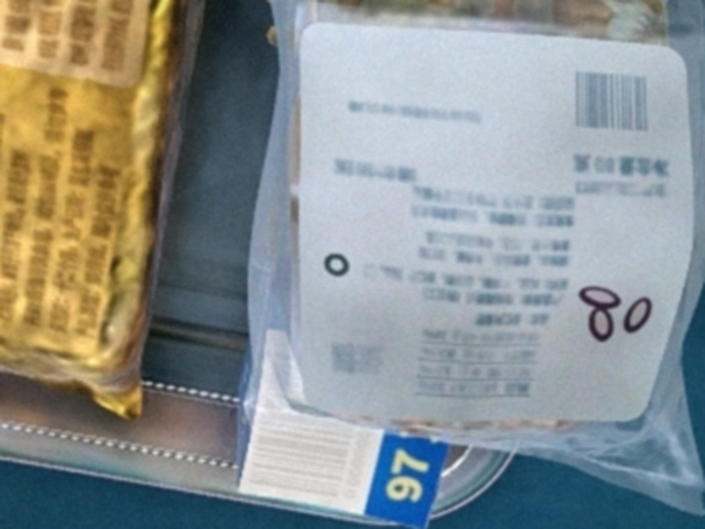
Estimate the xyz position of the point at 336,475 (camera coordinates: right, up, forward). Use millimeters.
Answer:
(-4, -49, 268)

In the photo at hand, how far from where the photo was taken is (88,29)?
230 millimetres

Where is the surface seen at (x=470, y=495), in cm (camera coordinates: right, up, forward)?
(3.2, -6.3, 31.6)

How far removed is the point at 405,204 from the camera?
0.19 m

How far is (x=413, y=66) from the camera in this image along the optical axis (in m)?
0.18

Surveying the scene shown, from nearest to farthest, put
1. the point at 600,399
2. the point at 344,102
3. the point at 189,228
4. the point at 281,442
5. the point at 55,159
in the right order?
the point at 344,102
the point at 600,399
the point at 55,159
the point at 281,442
the point at 189,228

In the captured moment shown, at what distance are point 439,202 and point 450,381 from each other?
3.4 centimetres

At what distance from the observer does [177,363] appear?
0.32 metres

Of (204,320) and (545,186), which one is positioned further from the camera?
(204,320)

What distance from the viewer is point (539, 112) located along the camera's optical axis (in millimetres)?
184

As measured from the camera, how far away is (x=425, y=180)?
0.19 meters

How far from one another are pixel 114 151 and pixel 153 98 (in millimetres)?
14

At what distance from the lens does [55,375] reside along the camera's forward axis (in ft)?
0.88

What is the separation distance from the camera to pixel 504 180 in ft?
0.61

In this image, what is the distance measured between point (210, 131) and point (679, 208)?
0.14 m

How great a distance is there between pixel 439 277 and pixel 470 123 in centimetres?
2.6

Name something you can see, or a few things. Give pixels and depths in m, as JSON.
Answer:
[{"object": "wrapped pastry packet", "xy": [565, 66], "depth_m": 0.183}, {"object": "gold wrapped snack packet", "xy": [61, 141], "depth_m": 0.238}]

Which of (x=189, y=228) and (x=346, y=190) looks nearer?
(x=346, y=190)
